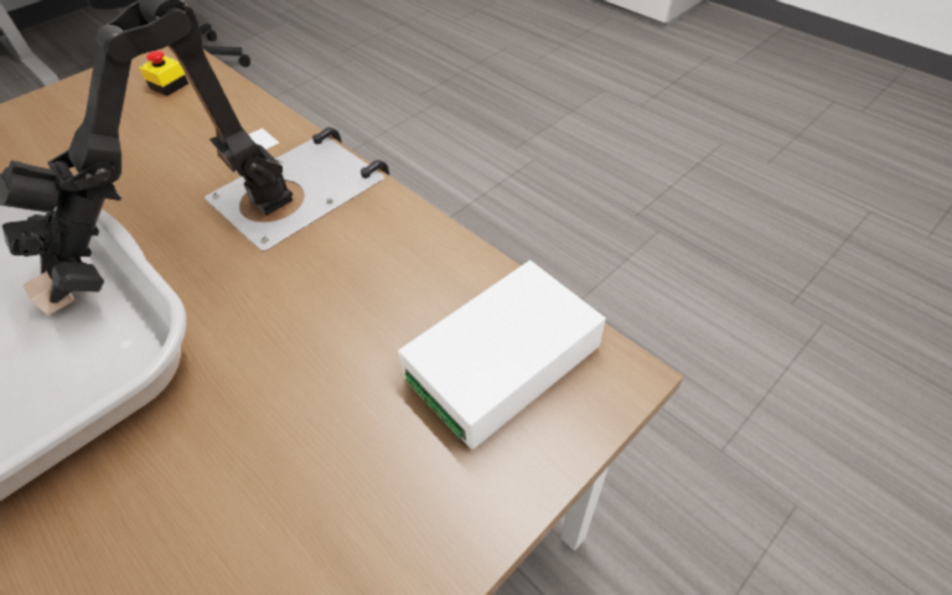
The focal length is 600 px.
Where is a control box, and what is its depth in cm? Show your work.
Pixel: (446, 367)
Edges: (429, 405), (569, 290)
Span in the image = sqrt((569 - 429)^2 + (405 - 290)^2) = 181 px
Physical span ≈ 27.2 cm
Depth = focal length * physical span / span in the image = 600 * 27.2 / 181 = 90.2 cm
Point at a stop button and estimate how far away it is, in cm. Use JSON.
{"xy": [159, 73], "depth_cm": 139.9}
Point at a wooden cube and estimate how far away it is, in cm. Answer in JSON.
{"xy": [41, 289], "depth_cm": 97.5}
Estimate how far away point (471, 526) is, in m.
0.762
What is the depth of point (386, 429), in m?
0.853
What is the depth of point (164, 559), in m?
0.748
